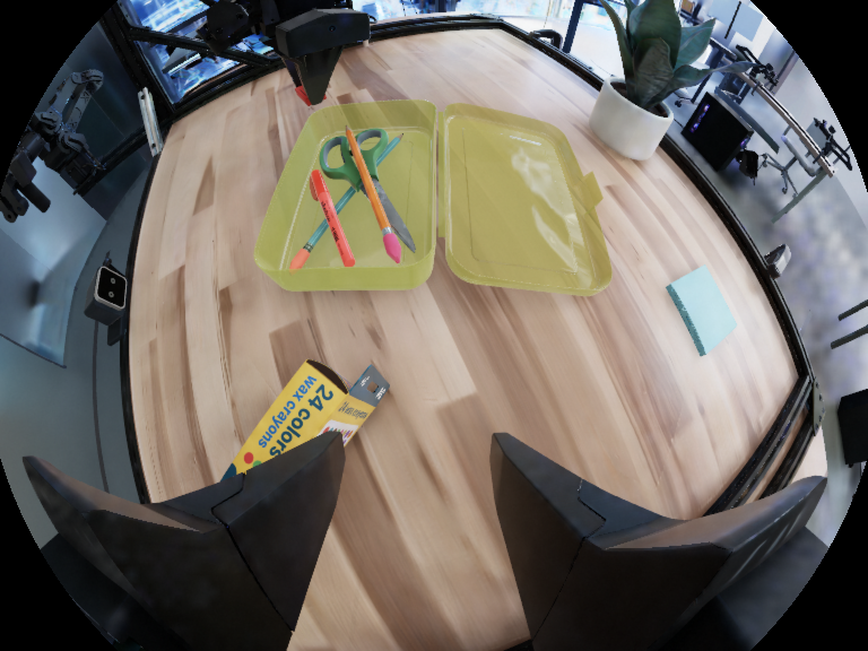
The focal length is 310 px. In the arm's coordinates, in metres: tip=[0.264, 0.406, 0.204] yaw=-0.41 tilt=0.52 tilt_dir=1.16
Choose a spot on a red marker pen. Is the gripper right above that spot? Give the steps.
Red marker pen: pixel (338, 229)
Spot straight below the gripper: (426, 441)
Error right in the picture ~ -0.070 m
Error up in the picture ~ 0.152 m
Picture right, in the arm's axes = (cos(yaw), sin(yaw)) = (cos(-0.41), sin(-0.41)) = (0.917, -0.399)
Picture up, in the arm's axes = (-sin(yaw), cos(yaw)) = (0.399, 0.917)
Move = error right * picture right + error up * picture up = -0.070 * (0.917, -0.399) + 0.152 * (0.399, 0.917) = (-0.004, 0.167) m
New position = tip + move = (0.264, 0.406) + (-0.004, 0.167) = (0.260, 0.573) m
Length of the move = sqrt((-0.004)**2 + 0.167**2) = 0.167 m
Lined up (within 0.02 m)? 0.167 >= 0.02, so no
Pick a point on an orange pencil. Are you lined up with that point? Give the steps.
Orange pencil: pixel (384, 227)
Spot straight below the gripper: (426, 441)
Error right in the picture ~ -0.032 m
Error up in the picture ~ 0.146 m
Picture right, in the arm's axes = (cos(yaw), sin(yaw)) = (cos(-0.41), sin(-0.41)) = (0.917, -0.399)
Picture up, in the arm's axes = (-sin(yaw), cos(yaw)) = (0.399, 0.917)
Move = error right * picture right + error up * picture up = -0.032 * (0.917, -0.399) + 0.146 * (0.399, 0.917) = (0.029, 0.147) m
New position = tip + move = (0.264, 0.406) + (0.029, 0.147) = (0.293, 0.553) m
Length of the move = sqrt(0.029**2 + 0.147**2) = 0.150 m
Lined up (within 0.02 m)? 0.150 >= 0.02, so no
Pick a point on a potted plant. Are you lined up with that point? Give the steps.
Potted plant: pixel (617, 107)
Spot straight below the gripper: (426, 441)
Error right in the picture ~ 0.215 m
Error up in the picture ~ 0.329 m
Picture right, in the arm's axes = (cos(yaw), sin(yaw)) = (cos(-0.41), sin(-0.41)) = (0.917, -0.399)
Picture up, in the arm's axes = (-sin(yaw), cos(yaw)) = (0.399, 0.917)
Move = error right * picture right + error up * picture up = 0.215 * (0.917, -0.399) + 0.329 * (0.399, 0.917) = (0.328, 0.216) m
New position = tip + move = (0.264, 0.406) + (0.328, 0.216) = (0.592, 0.622) m
Length of the move = sqrt(0.328**2 + 0.216**2) = 0.393 m
Lined up (within 0.02 m)? 0.393 >= 0.02, so no
